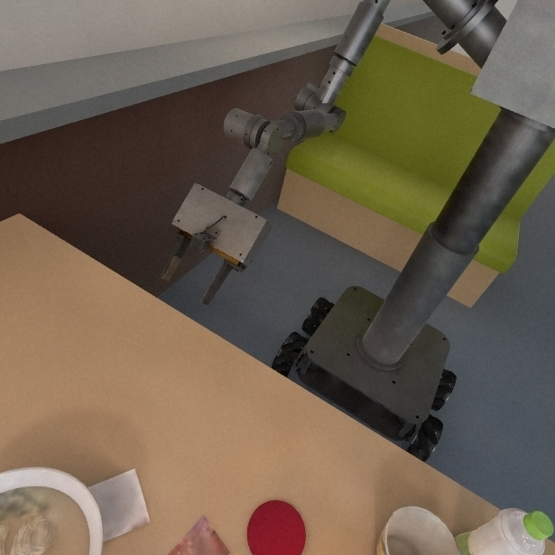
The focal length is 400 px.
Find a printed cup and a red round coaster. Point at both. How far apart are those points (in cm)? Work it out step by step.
Printed cup: pixel (426, 547), depth: about 62.5 cm
Red round coaster: pixel (275, 528), depth: about 62.0 cm
Offset in the image plane: about 24.0 cm
Depth offset = 62.5 - 62.0 = 0.5 cm
Distance = sqrt(offset in the image plane^2 + depth offset^2) = sqrt(24.0^2 + 0.5^2) = 24.0 cm
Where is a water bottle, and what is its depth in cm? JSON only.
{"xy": [498, 539], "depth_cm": 55.7}
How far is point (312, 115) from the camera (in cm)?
83.9
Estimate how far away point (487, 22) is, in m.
0.821
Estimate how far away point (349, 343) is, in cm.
150.8
